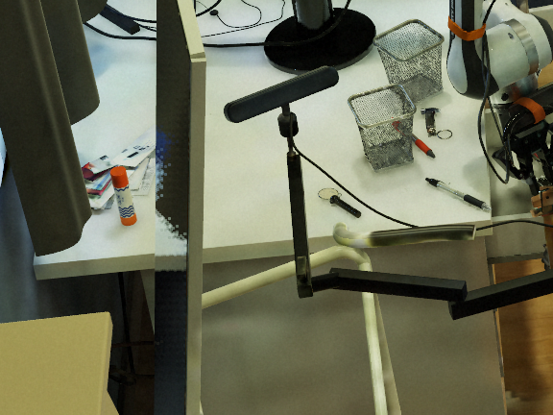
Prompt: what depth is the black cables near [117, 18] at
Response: 4.92m.

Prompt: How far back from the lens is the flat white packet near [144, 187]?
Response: About 4.51m from the camera.

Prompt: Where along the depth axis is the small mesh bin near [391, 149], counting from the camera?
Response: Close to 4.50m.

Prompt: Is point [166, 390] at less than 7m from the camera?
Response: Yes

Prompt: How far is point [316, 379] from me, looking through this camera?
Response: 4.59m from the camera.

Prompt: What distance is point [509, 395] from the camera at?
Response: Looks like 5.08m.

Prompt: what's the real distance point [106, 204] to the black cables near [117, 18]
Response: 0.56m or so.

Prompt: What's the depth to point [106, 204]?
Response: 4.48m.

